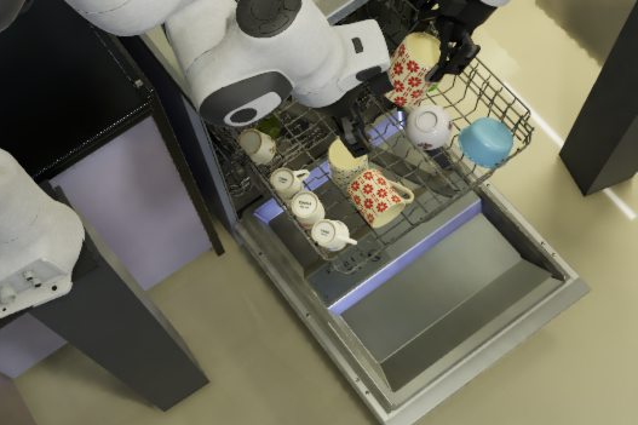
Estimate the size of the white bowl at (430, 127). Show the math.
Real size ≈ 9.3 cm
Edges: (412, 142), (445, 110)
Apparent size = √((445 - 412)² + (142 - 110)²) = 46 px
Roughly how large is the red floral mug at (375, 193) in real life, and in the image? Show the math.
Real size ≈ 12.1 cm
Edges: (357, 175), (397, 215)
Apparent size = √((397 - 357)² + (215 - 175)²) = 57 px
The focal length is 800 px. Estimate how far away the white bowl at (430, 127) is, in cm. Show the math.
Distance from the camera = focal length × real size / apparent size = 800 × 9.3 / 46 = 161.7 cm
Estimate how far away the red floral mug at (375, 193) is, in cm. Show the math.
Distance from the camera = focal length × real size / apparent size = 800 × 12.1 / 57 = 169.8 cm
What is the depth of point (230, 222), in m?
2.034
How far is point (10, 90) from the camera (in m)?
1.457
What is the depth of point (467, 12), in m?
1.149
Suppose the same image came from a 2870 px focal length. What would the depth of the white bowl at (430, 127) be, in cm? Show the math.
Distance from the camera = focal length × real size / apparent size = 2870 × 9.3 / 46 = 580.2 cm
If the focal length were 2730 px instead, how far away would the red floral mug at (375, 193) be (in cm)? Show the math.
Distance from the camera = focal length × real size / apparent size = 2730 × 12.1 / 57 = 579.5 cm
